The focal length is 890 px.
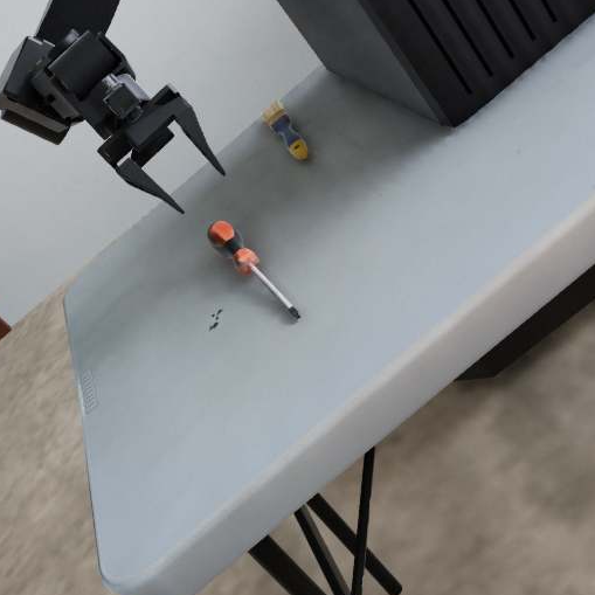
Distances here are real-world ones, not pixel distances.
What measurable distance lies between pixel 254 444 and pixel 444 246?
0.708ft

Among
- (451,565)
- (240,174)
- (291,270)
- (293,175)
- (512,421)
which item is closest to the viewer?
(291,270)

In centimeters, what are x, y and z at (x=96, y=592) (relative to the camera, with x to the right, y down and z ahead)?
(-42.9, 62.6, 189.1)

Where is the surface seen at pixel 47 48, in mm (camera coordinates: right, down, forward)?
(-311, -309, 1084)

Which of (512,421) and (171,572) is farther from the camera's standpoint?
(512,421)

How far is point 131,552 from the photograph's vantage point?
68.2cm

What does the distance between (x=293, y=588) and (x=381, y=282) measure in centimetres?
30.5

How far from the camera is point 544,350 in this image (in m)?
1.622

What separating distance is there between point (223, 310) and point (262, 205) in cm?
16.4

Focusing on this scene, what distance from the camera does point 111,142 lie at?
2.909 ft

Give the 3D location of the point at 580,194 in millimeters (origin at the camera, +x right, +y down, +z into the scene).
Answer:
(202, -74, 658)

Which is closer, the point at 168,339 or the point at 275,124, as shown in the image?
the point at 168,339

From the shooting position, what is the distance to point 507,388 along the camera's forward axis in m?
1.608

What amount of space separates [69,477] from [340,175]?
1.632m

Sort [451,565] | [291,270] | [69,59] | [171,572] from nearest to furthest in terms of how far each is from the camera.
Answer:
[171,572] < [291,270] < [69,59] < [451,565]

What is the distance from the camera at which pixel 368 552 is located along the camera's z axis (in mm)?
1386

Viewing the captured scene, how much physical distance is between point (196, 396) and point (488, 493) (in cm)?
82.5

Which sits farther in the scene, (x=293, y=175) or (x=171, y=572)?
(x=293, y=175)

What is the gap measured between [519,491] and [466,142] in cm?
79.6

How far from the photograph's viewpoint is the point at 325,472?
0.664m

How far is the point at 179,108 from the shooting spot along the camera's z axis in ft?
2.912

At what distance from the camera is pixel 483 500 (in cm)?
146.7

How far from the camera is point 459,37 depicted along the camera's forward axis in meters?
0.795
